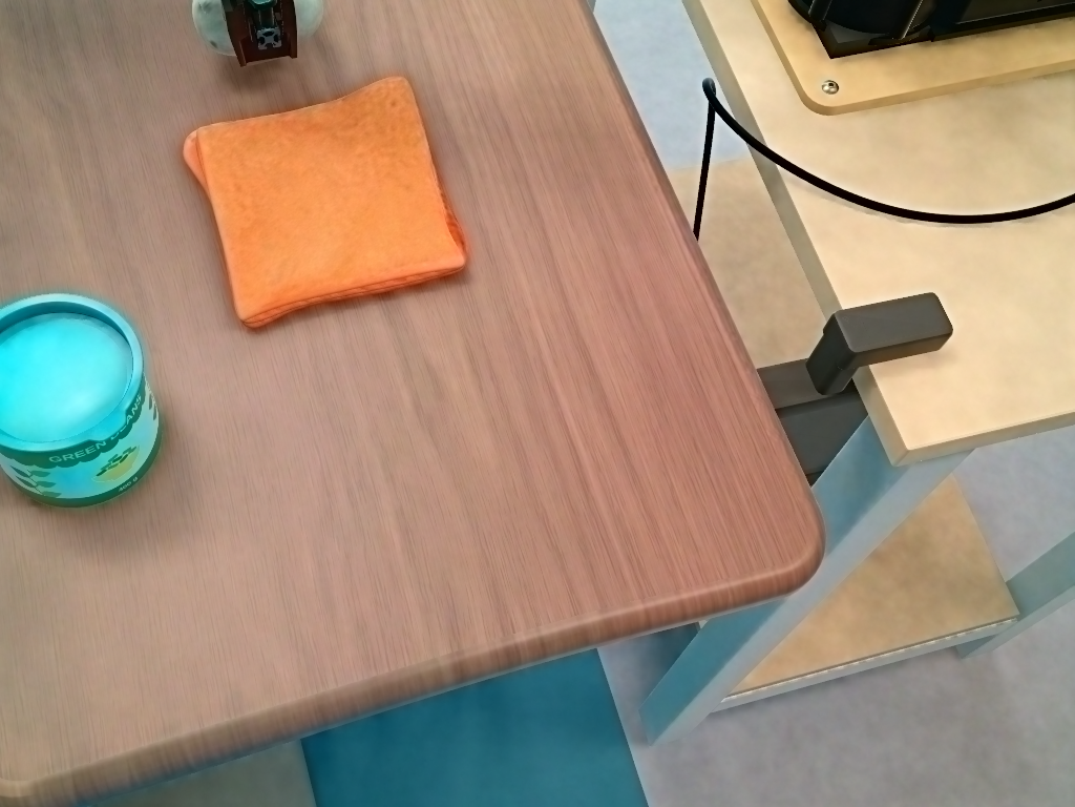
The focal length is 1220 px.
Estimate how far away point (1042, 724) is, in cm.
121.5
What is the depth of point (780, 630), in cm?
85.4
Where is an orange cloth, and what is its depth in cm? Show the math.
Location: (332, 222)
Edge pixels: (218, 230), (436, 171)
Apparent size = sqrt((436 - 218)^2 + (230 - 171)^2) = 226 px
True size: about 10.1 cm
Distance from the camera = focal length * true size / apparent size = 1220 * 10.1 / 226 = 54.5 cm
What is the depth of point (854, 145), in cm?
61.5
